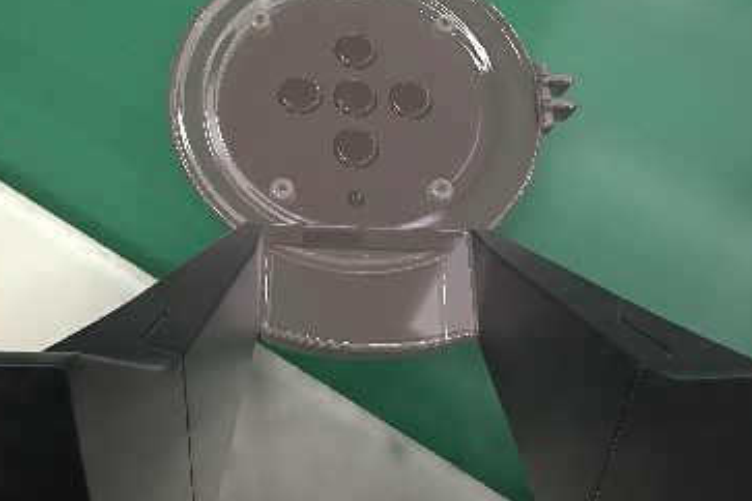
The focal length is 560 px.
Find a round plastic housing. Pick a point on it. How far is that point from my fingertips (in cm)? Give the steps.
Where the fingertips would meet: pixel (355, 250), depth ≈ 11.3 cm
Round plastic housing: pixel (398, 96), depth ≈ 13.9 cm
Forward = object depth − fingertip depth = 13.9 − 11.3 = 2.6 cm
Right of the fingertips ≈ 1.2 cm
Down from the fingertips ≈ -3.5 cm
Total distance = √(forward² + right² + down²) = √(2.6² + 1.2² + (-3.5)²) = 4.5 cm
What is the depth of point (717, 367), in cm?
6.1
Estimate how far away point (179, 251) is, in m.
0.13
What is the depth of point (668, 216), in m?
0.14
